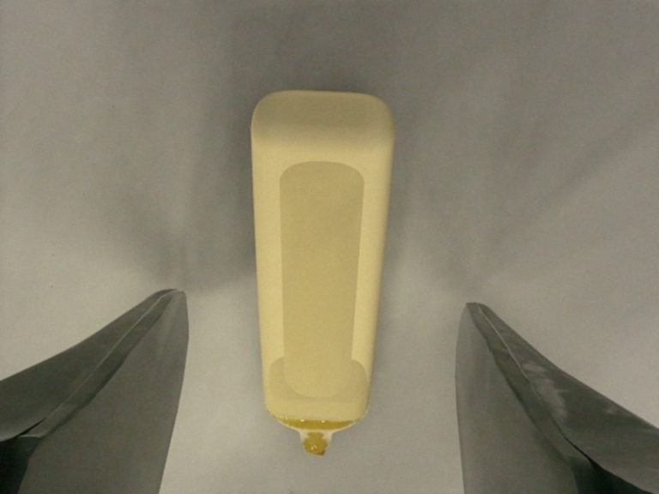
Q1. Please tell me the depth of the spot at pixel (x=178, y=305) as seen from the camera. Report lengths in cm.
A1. 14.4 cm.

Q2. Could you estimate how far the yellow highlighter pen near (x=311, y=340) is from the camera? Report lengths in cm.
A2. 14.6 cm.

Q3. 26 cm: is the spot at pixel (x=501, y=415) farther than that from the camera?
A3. No.

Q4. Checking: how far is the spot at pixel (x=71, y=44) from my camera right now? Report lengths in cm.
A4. 11.8 cm.

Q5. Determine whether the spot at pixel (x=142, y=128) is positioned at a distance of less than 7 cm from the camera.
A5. No.

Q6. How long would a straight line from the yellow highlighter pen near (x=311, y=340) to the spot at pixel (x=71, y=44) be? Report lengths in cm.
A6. 6.7 cm.

